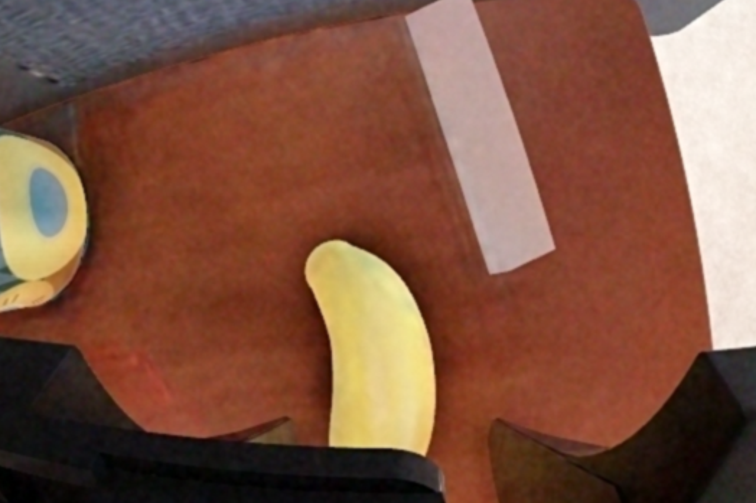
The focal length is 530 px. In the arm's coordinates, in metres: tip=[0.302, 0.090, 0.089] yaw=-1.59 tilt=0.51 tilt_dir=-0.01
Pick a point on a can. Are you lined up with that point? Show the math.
Can: at (13, 231)
Spot straight below the gripper: (392, 414)
Offset right in the picture ≈ -0.111 m
Offset up in the picture ≈ 0.061 m
Picture right, in the arm's axes = (cos(yaw), sin(yaw)) = (cos(-1.59), sin(-1.59)) = (-0.019, -1.000)
Picture up, in the arm's axes = (-sin(yaw), cos(yaw)) = (1.000, -0.019)
Move = offset right × picture right + offset up × picture up = -0.111 × (-0.019, -1.000) + 0.061 × (1.000, -0.019) = (0.063, 0.110) m
Target = tip + move = (0.302, 0.090) + (0.063, 0.110) = (0.365, 0.200) m
Length of the move = √(0.063² + 0.110²) = 0.127 m
Lined up (within 0.02 m)? 0.127 ≥ 0.02, so no
